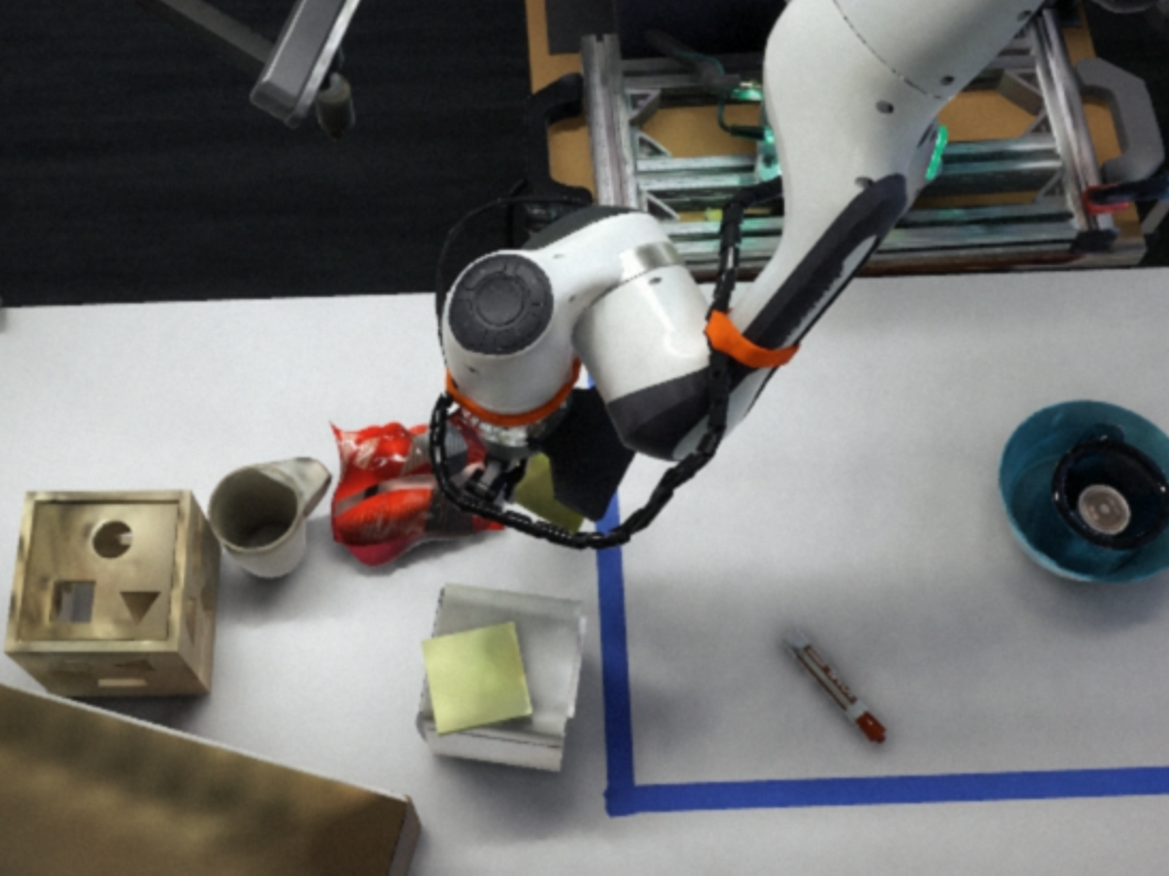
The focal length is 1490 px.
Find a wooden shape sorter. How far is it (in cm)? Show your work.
Location: (52, 541)
Opposite edges: (29, 572), (173, 572)
Size in pixels = 173 - 29 = 144 px
Physical size ≈ 11.9 cm
Distance from the camera = focal length · physical size / size in pixels = 1490 · 11.9 / 144 = 123.1 cm
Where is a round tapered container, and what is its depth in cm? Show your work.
Location: (257, 539)
Opposite edges: (241, 563), (282, 459)
Size in pixels = √((282 - 241)² + (563 - 459)²) = 112 px
Physical size ≈ 9.9 cm
Distance from the camera = focal length · physical size / size in pixels = 1490 · 9.9 / 112 = 131.7 cm
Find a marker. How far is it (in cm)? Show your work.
Location: (804, 657)
Opposite edges: (788, 634), (860, 715)
Size in pixels = √((860 - 788)² + (715 - 634)²) = 108 px
Physical size ≈ 9.2 cm
Distance from the camera = focal length · physical size / size in pixels = 1490 · 9.2 / 108 = 126.9 cm
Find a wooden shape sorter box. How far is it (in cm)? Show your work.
Location: (189, 676)
Opposite edges: (11, 592), (217, 592)
Size in pixels = 217 - 11 = 206 px
Physical size ≈ 18.6 cm
Distance from the camera = focal length · physical size / size in pixels = 1490 · 18.6 / 206 = 134.5 cm
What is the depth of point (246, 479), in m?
1.32
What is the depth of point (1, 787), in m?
1.16
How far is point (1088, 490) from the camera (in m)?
1.34
